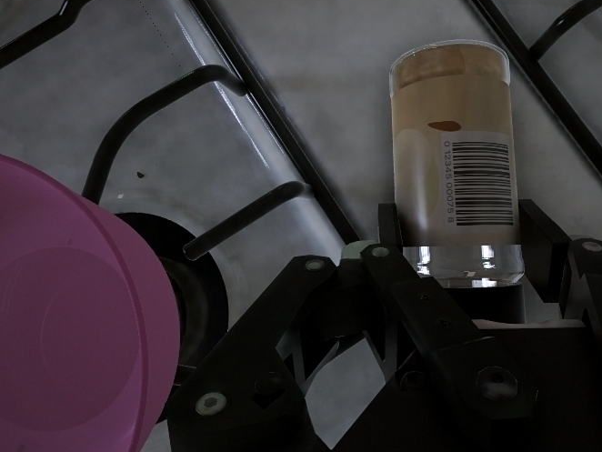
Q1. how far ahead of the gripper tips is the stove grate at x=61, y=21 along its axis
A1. 36 mm

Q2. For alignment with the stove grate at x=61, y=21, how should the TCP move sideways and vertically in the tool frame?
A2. Left 161 mm / up 74 mm

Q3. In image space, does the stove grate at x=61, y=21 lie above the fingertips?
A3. Yes

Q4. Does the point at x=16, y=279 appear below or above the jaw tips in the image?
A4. Below

